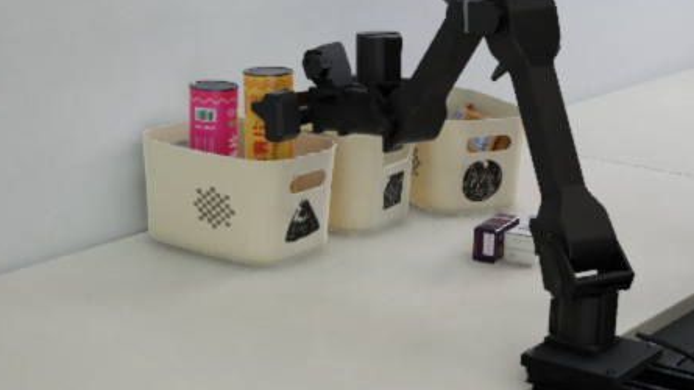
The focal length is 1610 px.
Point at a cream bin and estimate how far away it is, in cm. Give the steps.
Location: (189, 192)
Endpoints: (146, 182), (329, 200)
Size in pixels = √((329 − 146)² + (200 − 182)²) = 184 px
True size ≈ 24.8 cm
Distance = focal length × true size ÷ size in pixels = 1610 × 24.8 ÷ 184 = 217.0 cm
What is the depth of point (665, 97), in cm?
335.3
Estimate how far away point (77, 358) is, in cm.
176.2
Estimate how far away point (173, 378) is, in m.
1.716
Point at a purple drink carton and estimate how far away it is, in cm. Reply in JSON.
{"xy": [482, 244], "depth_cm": 215.6}
